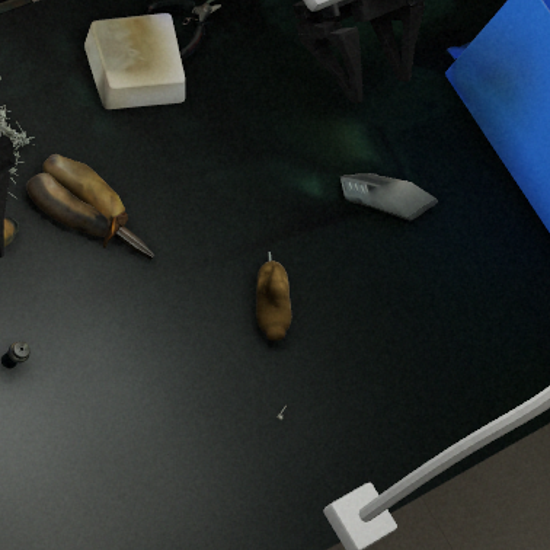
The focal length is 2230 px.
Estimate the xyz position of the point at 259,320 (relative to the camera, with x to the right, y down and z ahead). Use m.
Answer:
(-0.014, 0.042, 2.042)

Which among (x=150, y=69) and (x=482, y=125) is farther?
(x=482, y=125)

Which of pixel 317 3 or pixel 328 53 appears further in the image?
pixel 328 53

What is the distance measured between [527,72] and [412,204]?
0.558 ft

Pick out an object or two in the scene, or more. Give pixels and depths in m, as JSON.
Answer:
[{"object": "black handled pliers", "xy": [175, 6], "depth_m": 2.147}, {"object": "white square box", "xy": [118, 69], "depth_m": 2.060}, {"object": "small grey angular block", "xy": [411, 207], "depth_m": 2.162}]

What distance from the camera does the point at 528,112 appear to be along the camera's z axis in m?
2.187

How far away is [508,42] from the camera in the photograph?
7.110 ft

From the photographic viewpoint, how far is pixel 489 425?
1801mm

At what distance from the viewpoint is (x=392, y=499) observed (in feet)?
6.394

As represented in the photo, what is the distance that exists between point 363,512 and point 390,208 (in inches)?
12.65

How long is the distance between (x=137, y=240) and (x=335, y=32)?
10.26 inches

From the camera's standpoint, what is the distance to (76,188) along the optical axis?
2012mm

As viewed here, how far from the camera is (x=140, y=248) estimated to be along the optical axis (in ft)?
6.648

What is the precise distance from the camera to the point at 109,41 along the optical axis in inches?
81.43

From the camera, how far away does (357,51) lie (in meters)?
2.026

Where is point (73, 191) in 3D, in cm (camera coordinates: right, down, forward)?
(-18.3, -7.6, 201.6)

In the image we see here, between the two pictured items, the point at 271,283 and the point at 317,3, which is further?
the point at 271,283

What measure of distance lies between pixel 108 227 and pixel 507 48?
17.57 inches
